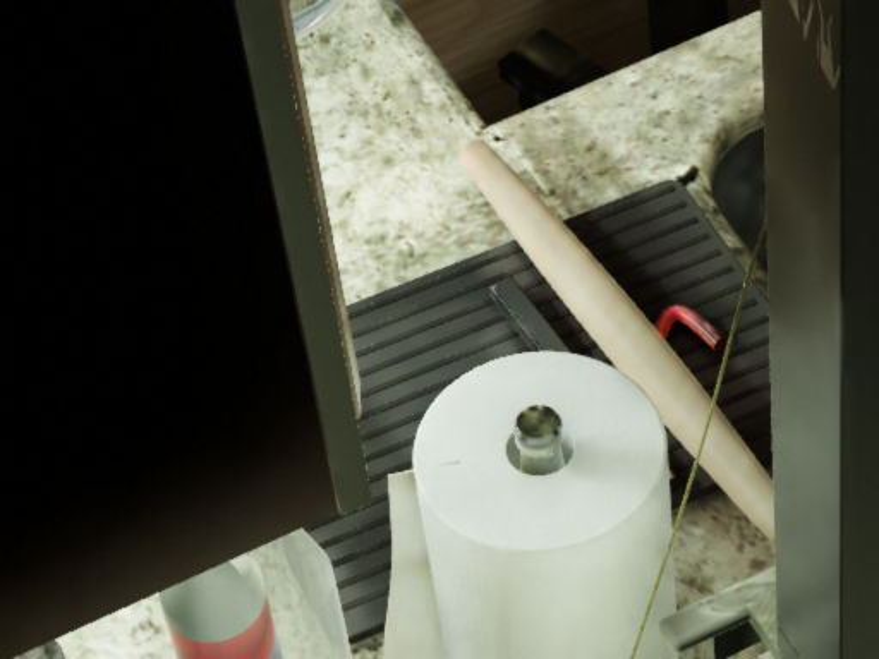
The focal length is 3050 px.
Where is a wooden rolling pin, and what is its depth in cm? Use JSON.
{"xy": [625, 349], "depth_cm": 224.9}
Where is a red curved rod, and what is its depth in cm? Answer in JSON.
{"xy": [706, 328], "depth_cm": 229.1}
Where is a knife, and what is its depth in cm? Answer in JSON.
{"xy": [519, 311], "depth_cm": 231.3}
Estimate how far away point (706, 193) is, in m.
2.42
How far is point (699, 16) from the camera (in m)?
3.28
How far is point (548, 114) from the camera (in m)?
2.48
